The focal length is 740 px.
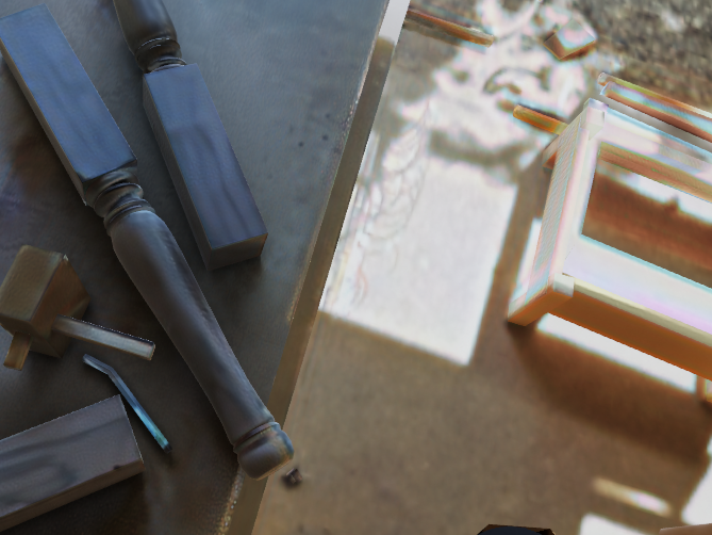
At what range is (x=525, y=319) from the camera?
1.536 m

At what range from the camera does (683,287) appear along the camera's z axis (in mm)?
1531

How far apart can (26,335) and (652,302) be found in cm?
123.6

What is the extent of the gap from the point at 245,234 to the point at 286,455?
8.11 inches

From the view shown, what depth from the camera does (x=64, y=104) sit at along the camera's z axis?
2.296 feet

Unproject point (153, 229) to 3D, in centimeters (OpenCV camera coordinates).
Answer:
(-19.1, -3.6, 68.1)

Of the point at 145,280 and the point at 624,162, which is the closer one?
the point at 145,280

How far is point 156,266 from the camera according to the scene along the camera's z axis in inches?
26.40

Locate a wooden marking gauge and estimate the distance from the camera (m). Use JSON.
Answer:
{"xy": [30, 298], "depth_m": 0.584}

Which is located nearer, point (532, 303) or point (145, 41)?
point (145, 41)

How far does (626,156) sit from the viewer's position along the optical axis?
161.1 centimetres

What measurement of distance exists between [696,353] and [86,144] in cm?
125.2

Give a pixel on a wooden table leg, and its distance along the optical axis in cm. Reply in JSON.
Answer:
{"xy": [184, 115], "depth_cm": 72.7}

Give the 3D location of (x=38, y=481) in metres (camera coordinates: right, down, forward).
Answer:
(-0.255, 0.171, 0.583)

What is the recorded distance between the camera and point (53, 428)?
601 millimetres

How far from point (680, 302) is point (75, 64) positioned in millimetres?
1248

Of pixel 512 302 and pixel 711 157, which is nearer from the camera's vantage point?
pixel 512 302

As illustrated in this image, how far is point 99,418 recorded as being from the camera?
612mm

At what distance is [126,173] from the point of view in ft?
2.286
